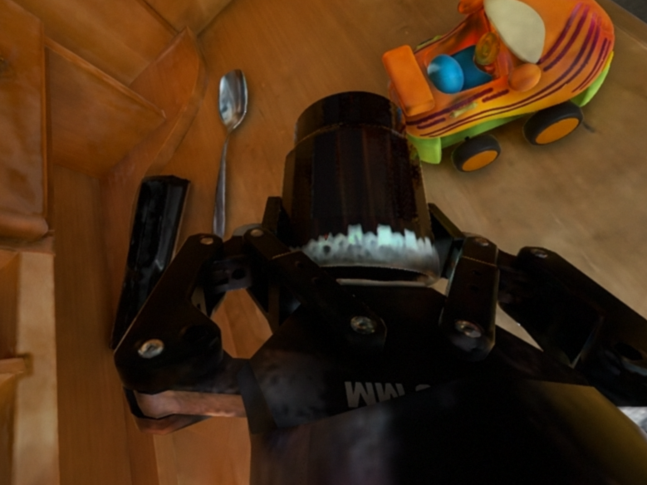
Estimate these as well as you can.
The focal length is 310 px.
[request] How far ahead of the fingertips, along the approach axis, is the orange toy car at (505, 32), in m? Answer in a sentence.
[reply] The forward offset of the orange toy car at (505, 32) from the gripper's fingertips along the tool axis is 0.035 m.
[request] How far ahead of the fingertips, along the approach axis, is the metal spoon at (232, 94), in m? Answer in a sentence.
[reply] The forward offset of the metal spoon at (232, 94) from the gripper's fingertips along the tool axis is 0.221 m.
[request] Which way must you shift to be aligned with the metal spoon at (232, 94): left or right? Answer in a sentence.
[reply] In this image, the metal spoon at (232, 94) sits on the gripper's left.
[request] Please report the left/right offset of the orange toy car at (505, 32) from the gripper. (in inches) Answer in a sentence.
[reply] Lining my fingers up with the orange toy car at (505, 32) takes a sideways move of 3.2 in right.
